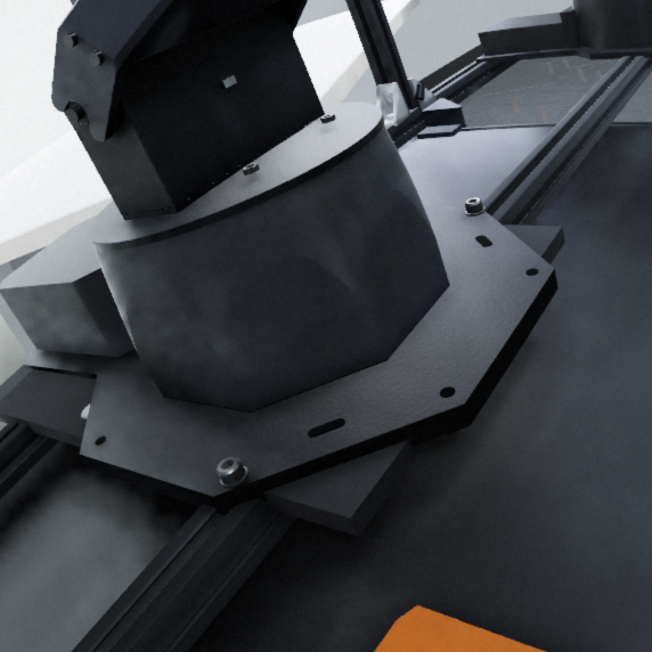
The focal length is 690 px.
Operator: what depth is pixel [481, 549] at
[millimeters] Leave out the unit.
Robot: 194
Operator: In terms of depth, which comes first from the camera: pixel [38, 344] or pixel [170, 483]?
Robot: pixel [170, 483]
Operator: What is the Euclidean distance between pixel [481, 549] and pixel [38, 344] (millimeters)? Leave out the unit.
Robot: 292
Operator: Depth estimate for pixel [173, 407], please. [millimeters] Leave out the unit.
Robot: 267
